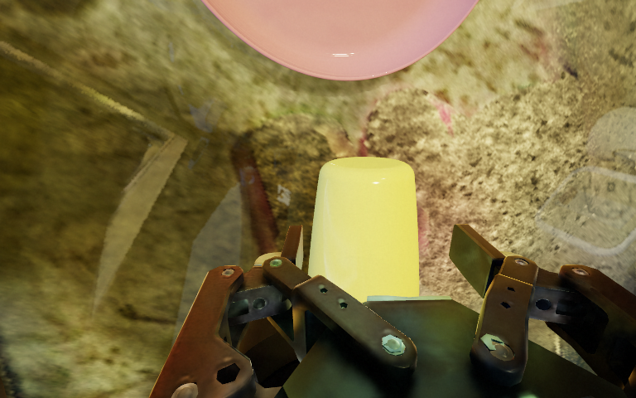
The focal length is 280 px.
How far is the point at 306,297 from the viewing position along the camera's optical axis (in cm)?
8.8

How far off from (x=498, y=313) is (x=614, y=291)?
2.02 inches

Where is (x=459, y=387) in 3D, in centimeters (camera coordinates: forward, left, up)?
(6.6, -3.4, -4.5)

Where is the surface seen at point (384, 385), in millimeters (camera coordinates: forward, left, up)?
(67, -16, -45)

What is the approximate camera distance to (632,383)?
71mm

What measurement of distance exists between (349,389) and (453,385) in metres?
0.03

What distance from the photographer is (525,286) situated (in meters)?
0.09

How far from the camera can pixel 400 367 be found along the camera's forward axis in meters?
0.07

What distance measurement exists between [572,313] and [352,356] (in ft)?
0.31

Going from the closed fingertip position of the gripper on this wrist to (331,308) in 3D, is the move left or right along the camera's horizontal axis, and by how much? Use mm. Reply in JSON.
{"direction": "left", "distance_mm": 29}

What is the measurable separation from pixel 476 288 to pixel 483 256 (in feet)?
0.06

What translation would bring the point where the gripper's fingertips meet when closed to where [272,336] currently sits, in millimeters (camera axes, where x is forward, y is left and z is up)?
(33, 67, -83)

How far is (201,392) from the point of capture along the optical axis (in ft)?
0.21

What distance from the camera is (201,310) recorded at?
88 millimetres

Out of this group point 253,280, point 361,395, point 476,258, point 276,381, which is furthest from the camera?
point 276,381

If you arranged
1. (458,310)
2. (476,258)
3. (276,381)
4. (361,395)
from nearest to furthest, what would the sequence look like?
(361,395) < (458,310) < (476,258) < (276,381)

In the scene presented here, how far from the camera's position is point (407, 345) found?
0.07 metres

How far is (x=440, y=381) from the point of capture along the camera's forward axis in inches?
2.65

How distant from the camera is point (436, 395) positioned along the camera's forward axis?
6.4cm

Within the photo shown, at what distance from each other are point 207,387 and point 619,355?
12.6cm

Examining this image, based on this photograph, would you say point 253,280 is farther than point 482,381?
Yes

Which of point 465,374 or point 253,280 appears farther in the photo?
point 253,280

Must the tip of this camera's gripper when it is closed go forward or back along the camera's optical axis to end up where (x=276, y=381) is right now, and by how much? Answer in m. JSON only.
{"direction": "forward", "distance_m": 0.050}

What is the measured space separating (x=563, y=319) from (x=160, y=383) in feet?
0.46

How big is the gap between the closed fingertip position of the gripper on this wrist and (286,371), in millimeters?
141

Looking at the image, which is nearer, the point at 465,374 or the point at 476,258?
the point at 465,374

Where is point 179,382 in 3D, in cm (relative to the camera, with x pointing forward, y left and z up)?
(6.6, 3.3, -4.4)
